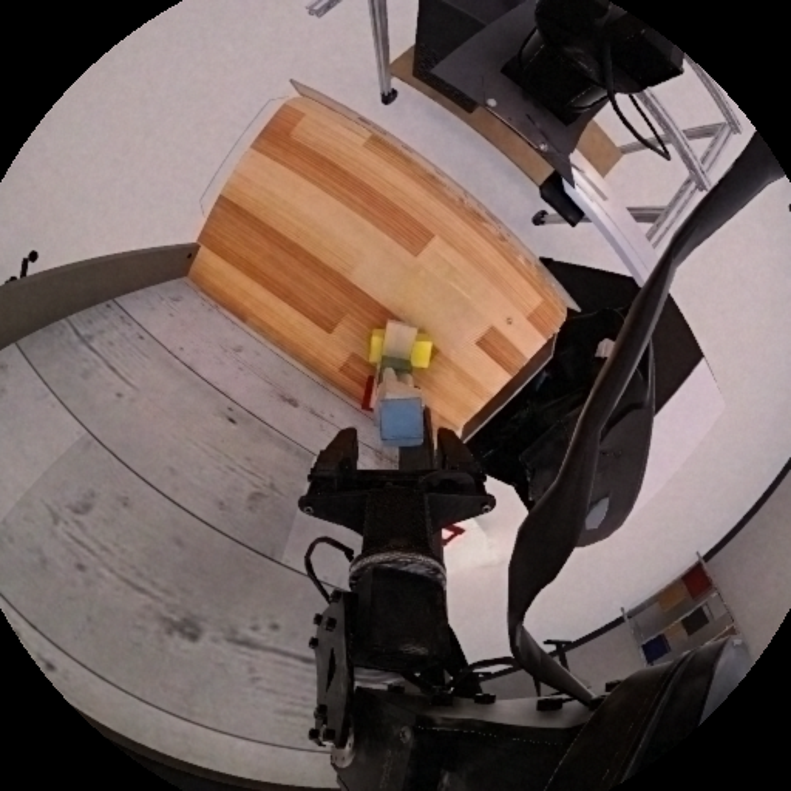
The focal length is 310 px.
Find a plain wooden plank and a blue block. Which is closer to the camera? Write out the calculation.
Plain wooden plank: pixel (396, 346), depth ≈ 28.3 cm
Blue block: pixel (403, 416), depth ≈ 21.0 cm
Depths: 21.0 < 28.3
Closer: blue block
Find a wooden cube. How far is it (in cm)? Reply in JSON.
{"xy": [400, 393], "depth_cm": 22.1}
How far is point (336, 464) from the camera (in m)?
0.16
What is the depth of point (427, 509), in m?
0.13
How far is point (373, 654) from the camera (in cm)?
7.2
